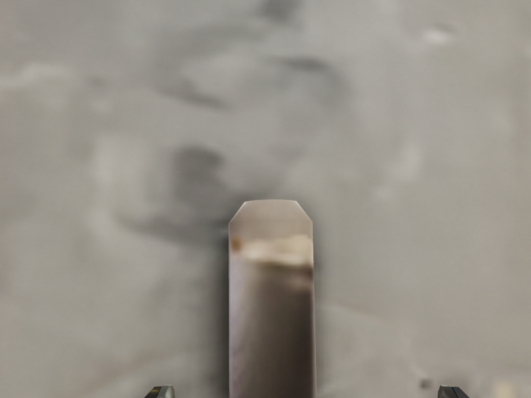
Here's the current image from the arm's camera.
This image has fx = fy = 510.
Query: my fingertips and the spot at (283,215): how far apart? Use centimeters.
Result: Close to 3.1 centimeters.
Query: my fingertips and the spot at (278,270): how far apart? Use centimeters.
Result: Close to 2.2 centimeters.
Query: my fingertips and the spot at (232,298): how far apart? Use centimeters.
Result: Close to 2.1 centimeters.
